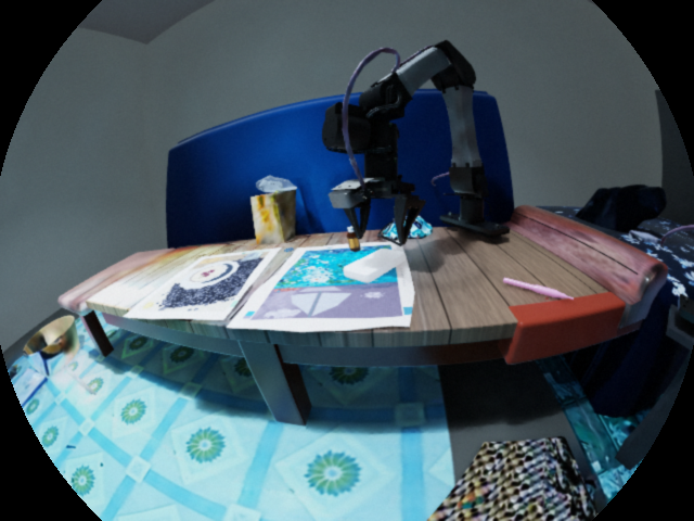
- How far are the black bag at x=614, y=202 and the pink pen at x=542, y=290 from each other?
- 59.3 centimeters
- How far away does the point at x=593, y=250 sit from the point where this was shot?
- 31.0 centimeters
- How far does the cardboard box at x=271, y=206 lie from the point of view of this shot?
- 64.4 centimeters
- Is the distance from the camera to the black bag at x=614, y=202 smaller than the distance from the camera to the pink pen at x=542, y=290? Yes or no?
- no
